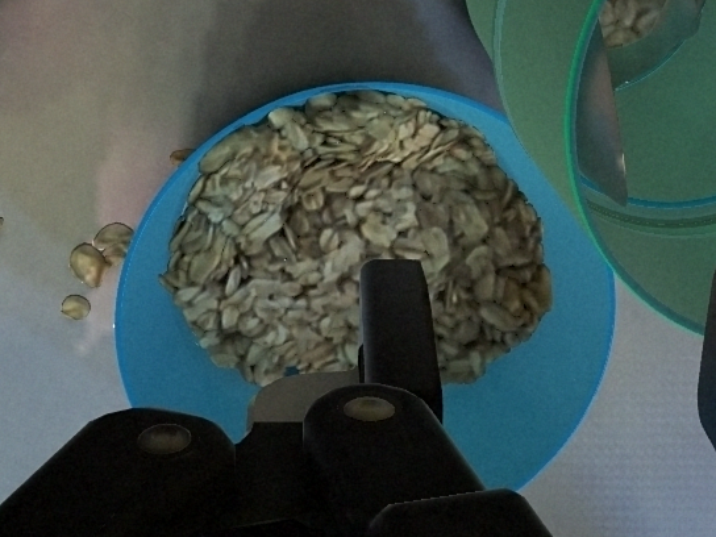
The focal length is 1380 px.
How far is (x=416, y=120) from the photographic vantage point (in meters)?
0.335

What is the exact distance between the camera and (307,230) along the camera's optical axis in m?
0.353

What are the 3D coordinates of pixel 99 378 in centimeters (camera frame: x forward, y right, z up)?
(37.5, -7.0, -3.0)

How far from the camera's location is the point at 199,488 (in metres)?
0.113

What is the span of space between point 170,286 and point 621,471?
0.484 feet

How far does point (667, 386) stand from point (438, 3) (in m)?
0.131

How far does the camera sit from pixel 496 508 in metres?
0.101

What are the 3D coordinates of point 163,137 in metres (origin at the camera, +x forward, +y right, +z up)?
(0.353, -0.049, 0.033)

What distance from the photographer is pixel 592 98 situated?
0.209 metres

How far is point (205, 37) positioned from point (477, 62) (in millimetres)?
69

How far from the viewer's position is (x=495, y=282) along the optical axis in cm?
35.9

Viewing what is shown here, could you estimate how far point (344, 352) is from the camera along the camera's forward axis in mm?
368

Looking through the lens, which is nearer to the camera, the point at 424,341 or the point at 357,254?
the point at 424,341

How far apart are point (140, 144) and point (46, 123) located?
0.024 m

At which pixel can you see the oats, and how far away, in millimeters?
(375, 117), 332 millimeters

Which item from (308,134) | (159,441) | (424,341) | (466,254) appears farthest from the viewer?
(466,254)

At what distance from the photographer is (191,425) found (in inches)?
4.75

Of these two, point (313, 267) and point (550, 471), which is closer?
point (313, 267)
